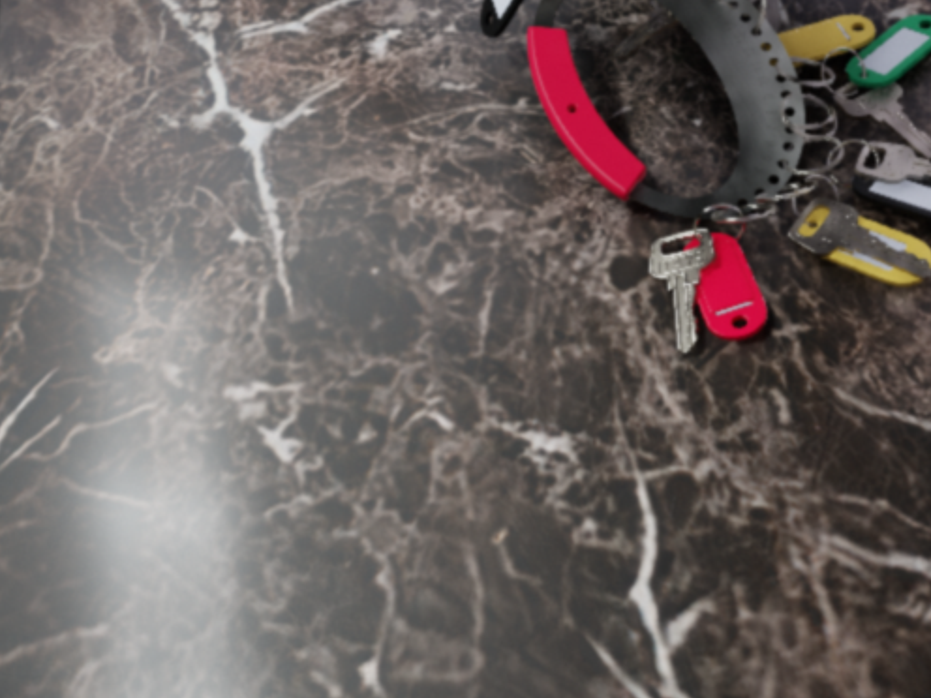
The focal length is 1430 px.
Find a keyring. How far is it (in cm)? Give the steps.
Pixel: (747, 100)
Endpoints: (533, 78), (799, 87)
Size in the image = sqrt((799 - 533)**2 + (87 - 78)**2) = 266 px
Real size ~ 10.1 cm
Distance from the camera = focal length * real size / size in the image = 1430 * 10.1 / 266 = 54.3 cm
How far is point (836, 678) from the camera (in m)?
0.408
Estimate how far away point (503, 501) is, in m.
0.459
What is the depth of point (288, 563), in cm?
45.6
